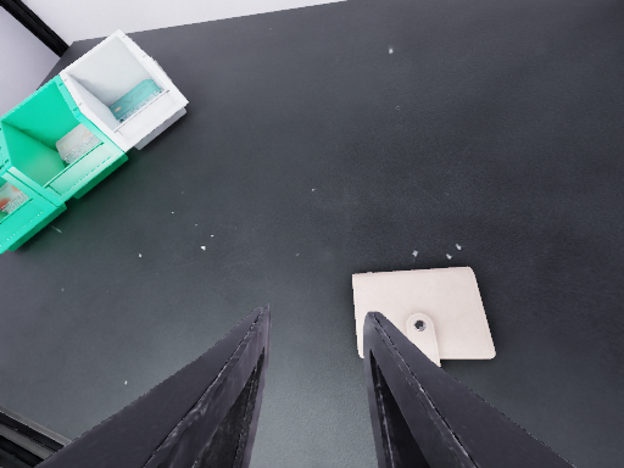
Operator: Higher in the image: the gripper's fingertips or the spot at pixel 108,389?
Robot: the gripper's fingertips
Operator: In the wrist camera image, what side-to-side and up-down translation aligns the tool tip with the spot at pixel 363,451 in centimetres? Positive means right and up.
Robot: [+3.9, -17.2]
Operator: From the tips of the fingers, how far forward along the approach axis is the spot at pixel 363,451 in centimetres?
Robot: 3.3
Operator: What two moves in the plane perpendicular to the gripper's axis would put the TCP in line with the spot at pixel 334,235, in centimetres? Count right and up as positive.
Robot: [+1.9, -4.5]
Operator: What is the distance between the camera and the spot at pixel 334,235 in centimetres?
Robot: 27.3
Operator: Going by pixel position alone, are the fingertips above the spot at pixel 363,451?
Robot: yes
